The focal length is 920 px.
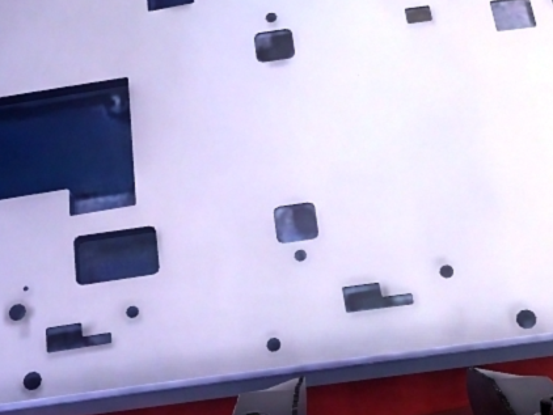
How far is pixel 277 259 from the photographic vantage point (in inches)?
11.14

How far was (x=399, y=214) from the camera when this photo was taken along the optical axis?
0.932 ft

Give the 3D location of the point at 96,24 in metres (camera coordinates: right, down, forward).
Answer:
(-0.062, -0.063, 0.329)

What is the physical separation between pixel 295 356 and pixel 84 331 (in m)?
0.07

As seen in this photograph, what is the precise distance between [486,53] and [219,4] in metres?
0.09

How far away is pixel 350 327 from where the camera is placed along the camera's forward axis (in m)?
0.27

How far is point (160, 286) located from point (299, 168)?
0.06 m

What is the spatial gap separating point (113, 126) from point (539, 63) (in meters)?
0.14

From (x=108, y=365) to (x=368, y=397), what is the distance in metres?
0.09

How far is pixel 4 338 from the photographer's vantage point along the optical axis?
0.935 feet

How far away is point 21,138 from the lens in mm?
320

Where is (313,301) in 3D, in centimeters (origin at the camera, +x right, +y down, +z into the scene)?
(1.1, 2.8, 27.6)

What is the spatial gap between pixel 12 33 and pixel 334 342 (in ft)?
0.53

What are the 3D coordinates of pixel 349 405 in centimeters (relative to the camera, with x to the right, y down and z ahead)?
(2.4, 6.5, 30.0)

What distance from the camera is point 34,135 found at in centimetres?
32.0

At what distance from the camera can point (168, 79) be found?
1.034ft

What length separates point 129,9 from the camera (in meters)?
0.33

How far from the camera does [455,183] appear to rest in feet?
0.94
